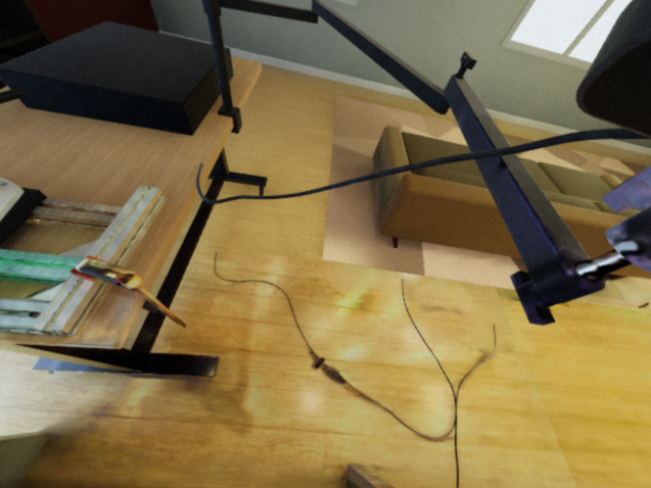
### Please tell me the depth of the spot at pixel (70, 58) as seen from the camera. In cm, please. A rough figure will do.
~61 centimeters

### Along the viewing direction, how far away is the spot at pixel (593, 97) (cm)? A rough figure will do.
~7 centimeters

### Which one is closer up, the spot at pixel (561, 358) or the spot at pixel (40, 388)?
The spot at pixel (40, 388)

### Is the distance from the camera to the spot at pixel (192, 362) smaller than the distance from the camera to the spot at pixel (443, 103)?
No

### Find the depth of the spot at pixel (439, 429). In cm, please. A rough figure will do.
~101 centimeters

### Measure the spot at pixel (70, 58) to the spot at pixel (593, 97), straight line. In cm, please. A rough figure will do.
~105 centimeters

